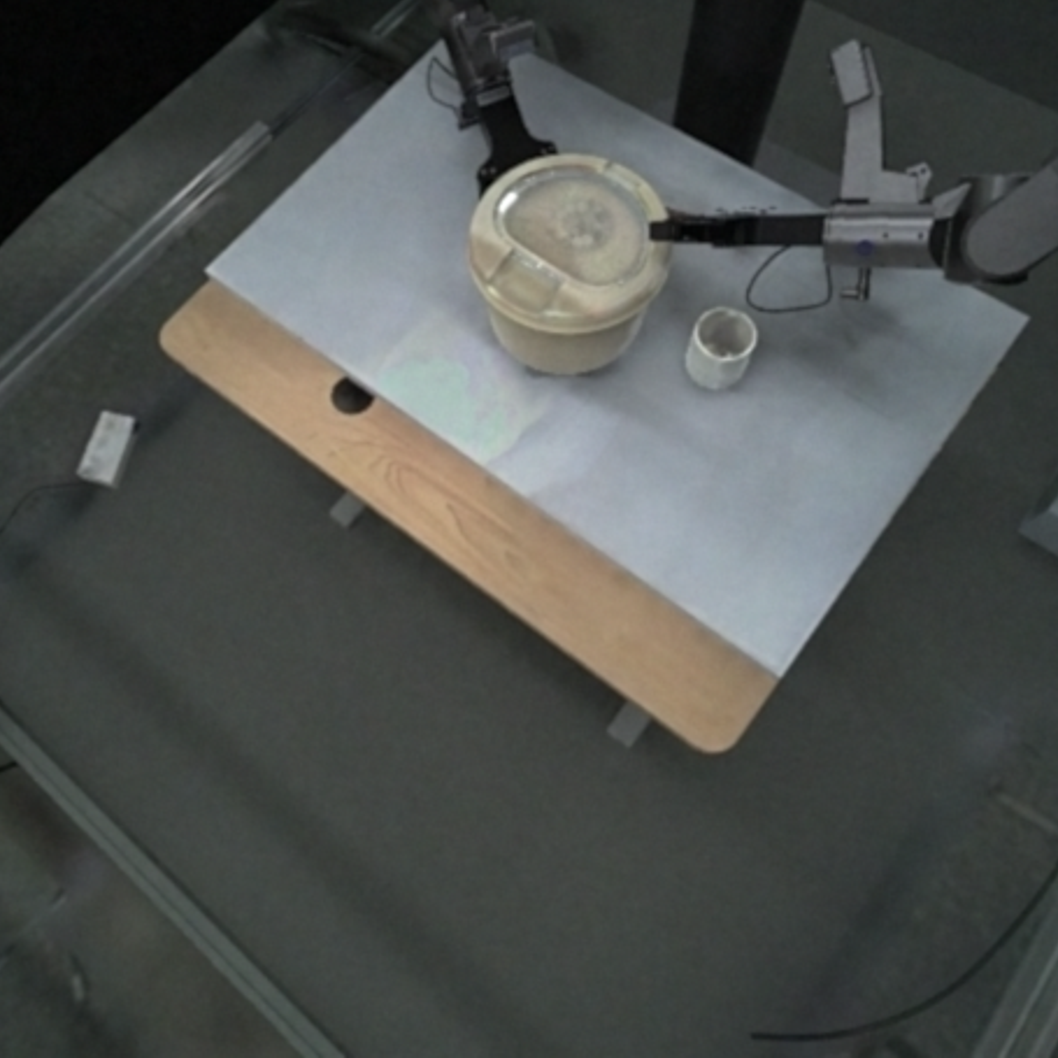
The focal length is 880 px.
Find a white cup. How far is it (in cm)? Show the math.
Pixel: (717, 336)
Edges: (707, 388), (733, 309)
Size in the image = sqrt((733 - 707)**2 + (388 - 309)**2) = 83 px
Physical size ~ 8.6 cm
Distance = focal length * physical size / size in the image = 880 * 8.6 / 83 = 91.2 cm
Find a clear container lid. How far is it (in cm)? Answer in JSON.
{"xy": [584, 212], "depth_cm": 86.8}
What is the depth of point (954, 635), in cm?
148.9
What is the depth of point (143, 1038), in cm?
133.7
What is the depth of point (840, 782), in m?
1.413
